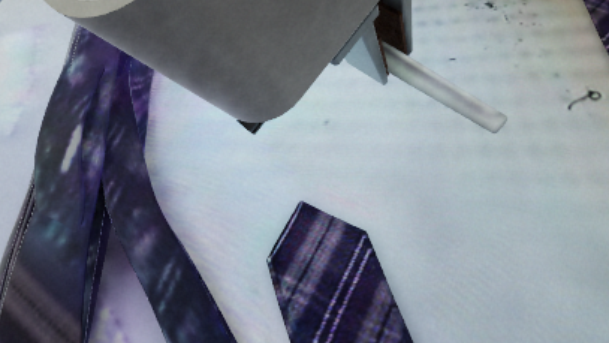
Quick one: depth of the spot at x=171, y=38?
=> 81 millimeters
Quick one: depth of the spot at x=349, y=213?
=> 330 millimeters
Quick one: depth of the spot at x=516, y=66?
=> 384 millimeters
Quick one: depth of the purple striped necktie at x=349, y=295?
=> 296 millimeters
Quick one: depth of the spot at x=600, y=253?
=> 300 millimeters
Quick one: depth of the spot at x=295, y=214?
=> 329 millimeters
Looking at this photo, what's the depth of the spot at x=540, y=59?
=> 385 millimeters
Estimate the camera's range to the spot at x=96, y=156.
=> 324 millimeters
